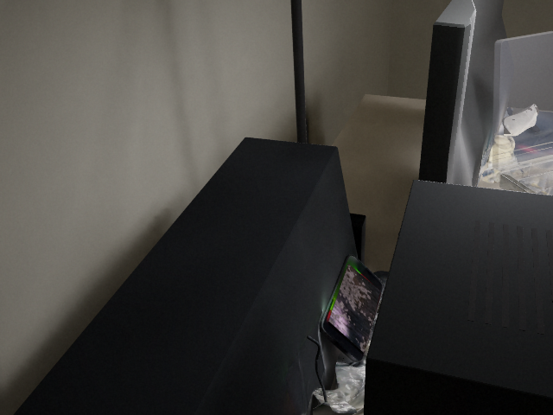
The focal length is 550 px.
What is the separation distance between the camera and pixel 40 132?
639 millimetres

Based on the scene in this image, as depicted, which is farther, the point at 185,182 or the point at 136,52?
the point at 185,182

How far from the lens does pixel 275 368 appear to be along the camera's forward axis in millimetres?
582

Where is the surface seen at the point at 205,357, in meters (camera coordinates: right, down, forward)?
(-0.063, 0.132, 0.485)

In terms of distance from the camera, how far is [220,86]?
105.0 centimetres

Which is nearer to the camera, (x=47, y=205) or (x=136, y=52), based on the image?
(x=47, y=205)

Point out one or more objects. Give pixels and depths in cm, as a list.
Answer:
- black rectangular box [358,236]: 87.6 cm

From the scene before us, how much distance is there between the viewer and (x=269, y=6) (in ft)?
3.97

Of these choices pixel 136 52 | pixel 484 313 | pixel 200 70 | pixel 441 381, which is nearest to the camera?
pixel 441 381

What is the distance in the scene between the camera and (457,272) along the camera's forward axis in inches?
14.90

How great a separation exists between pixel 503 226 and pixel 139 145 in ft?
1.87

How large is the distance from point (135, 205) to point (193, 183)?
0.589 ft

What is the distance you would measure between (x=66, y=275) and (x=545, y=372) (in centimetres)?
59.3

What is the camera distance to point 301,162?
30.10 inches

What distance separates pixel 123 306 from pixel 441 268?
0.32 meters

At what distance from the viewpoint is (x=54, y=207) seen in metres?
0.68

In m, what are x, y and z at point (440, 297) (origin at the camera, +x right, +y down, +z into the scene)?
(0.107, 0.059, 0.359)

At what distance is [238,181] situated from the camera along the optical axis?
73.2 centimetres
